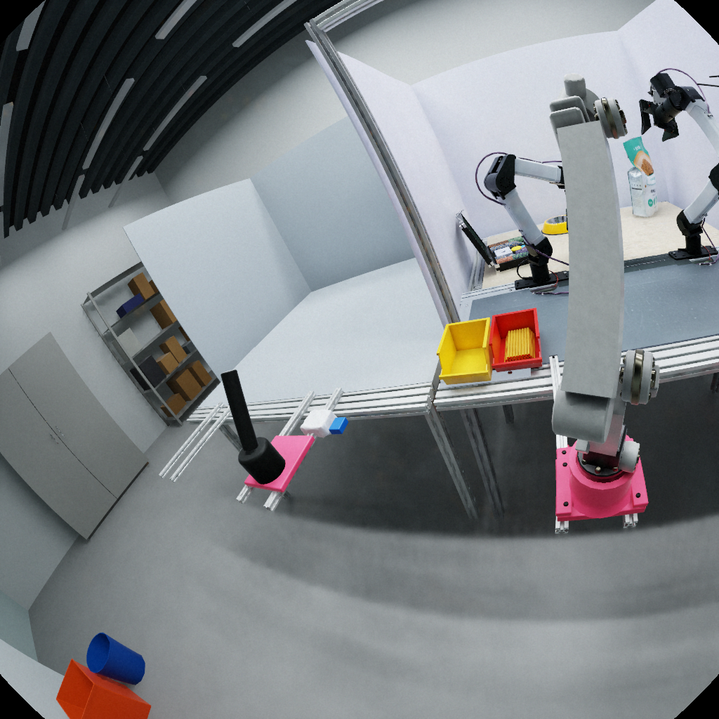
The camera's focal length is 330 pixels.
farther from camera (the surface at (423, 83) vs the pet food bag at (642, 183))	surface at (423, 83)
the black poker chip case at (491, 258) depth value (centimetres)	126.4
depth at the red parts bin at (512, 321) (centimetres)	78.6
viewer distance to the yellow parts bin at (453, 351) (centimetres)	85.7
